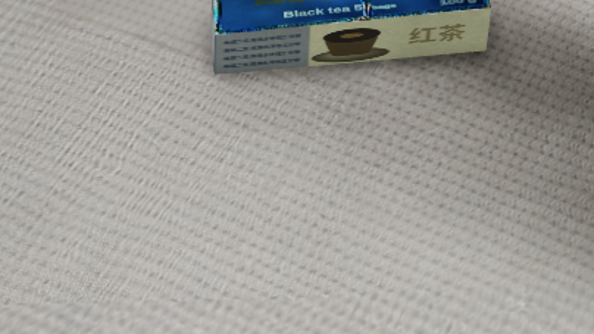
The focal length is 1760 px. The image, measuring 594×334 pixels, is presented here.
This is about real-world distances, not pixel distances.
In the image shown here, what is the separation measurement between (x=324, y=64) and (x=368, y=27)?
50 millimetres

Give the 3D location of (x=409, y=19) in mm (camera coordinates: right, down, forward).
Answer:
(84, -109, 1314)

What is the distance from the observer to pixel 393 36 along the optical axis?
132.6 centimetres

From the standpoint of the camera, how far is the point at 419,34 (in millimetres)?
1329

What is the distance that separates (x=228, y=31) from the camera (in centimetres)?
130.1

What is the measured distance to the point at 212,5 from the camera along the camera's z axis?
1332mm

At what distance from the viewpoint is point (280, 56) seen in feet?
4.361

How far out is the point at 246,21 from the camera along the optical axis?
1.307 meters

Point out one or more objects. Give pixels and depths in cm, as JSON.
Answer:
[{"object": "long blue box", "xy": [346, 31], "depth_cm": 131.5}]

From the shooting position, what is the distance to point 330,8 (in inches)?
51.79

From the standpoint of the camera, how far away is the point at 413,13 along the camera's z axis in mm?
1311

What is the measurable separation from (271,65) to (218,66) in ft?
0.132

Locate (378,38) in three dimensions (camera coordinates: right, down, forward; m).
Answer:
(0.061, -0.096, 1.327)

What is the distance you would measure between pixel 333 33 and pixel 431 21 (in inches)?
2.93

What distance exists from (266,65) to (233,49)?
0.034m
